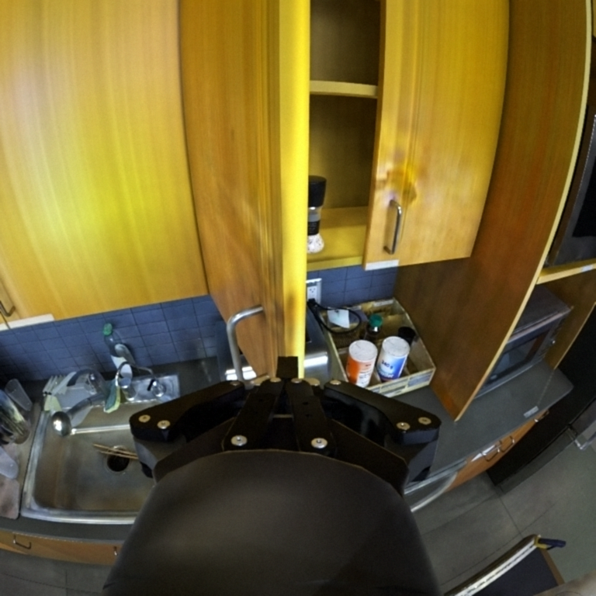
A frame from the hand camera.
**How far forward must the end effector still travel before its fingertips draw level with point (372, 200)?**
about 36.8 centimetres

**Along the approach direction, how far is point (174, 129) past the fingertips?**
about 21.9 centimetres

**Point (372, 200) — how much sideways and how much up or down to line up?**
right by 13.9 centimetres, up by 16.0 centimetres

**Operator question: is point (174, 129) on the right of the gripper?**
no

**For the next grasp on point (180, 164), shift left or shift right?**
left

**What distance is point (180, 164) from the camera at?**
about 40.0 centimetres

